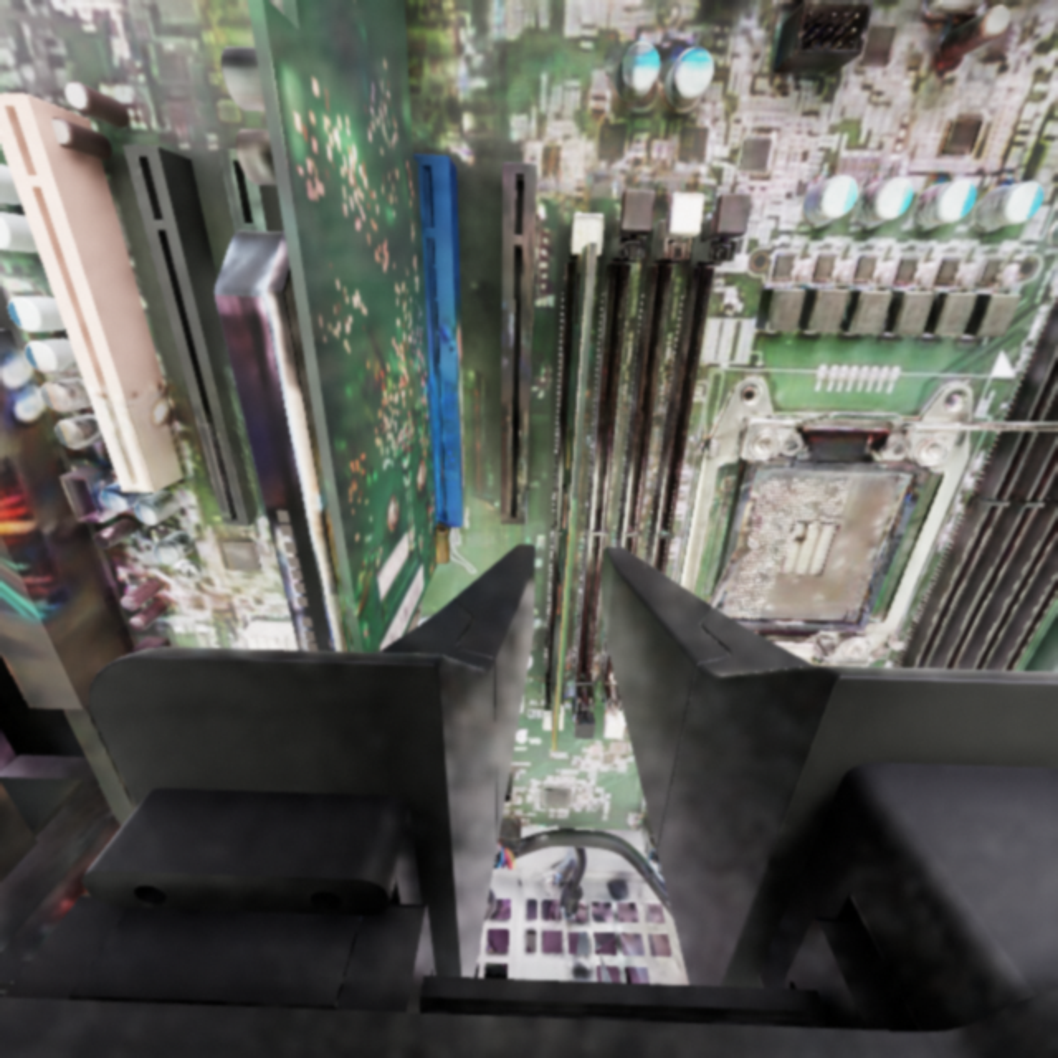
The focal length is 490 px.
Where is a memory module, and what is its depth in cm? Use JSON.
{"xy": [564, 602], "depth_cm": 12.7}
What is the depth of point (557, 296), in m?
0.127
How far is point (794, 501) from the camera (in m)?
0.146
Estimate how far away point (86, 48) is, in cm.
10.7
